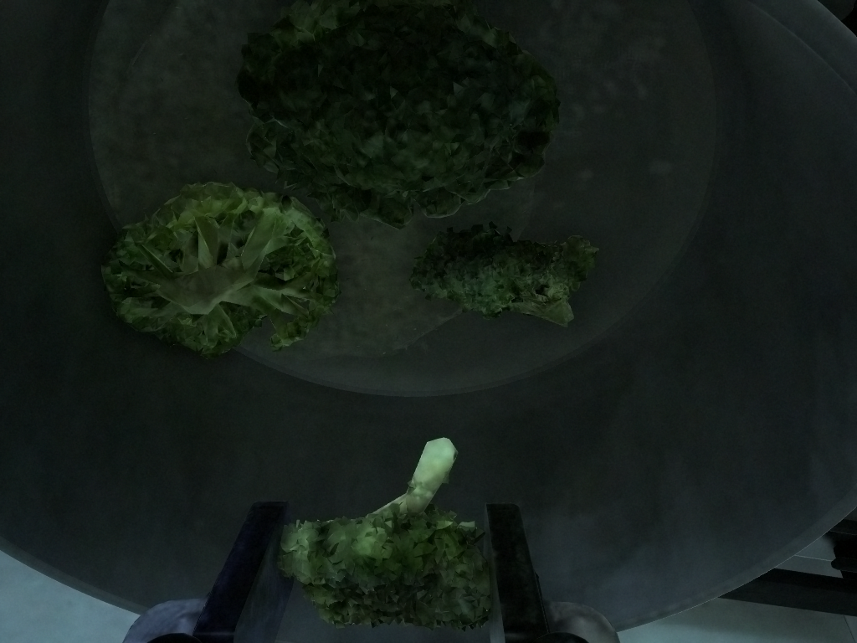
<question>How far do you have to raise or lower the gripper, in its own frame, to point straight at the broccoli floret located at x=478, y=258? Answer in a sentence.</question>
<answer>It's 4.2 centimetres up.</answer>
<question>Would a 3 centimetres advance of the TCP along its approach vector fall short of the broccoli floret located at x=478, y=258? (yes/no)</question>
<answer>yes</answer>
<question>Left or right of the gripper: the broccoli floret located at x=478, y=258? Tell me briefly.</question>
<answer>The broccoli floret located at x=478, y=258? right.</answer>
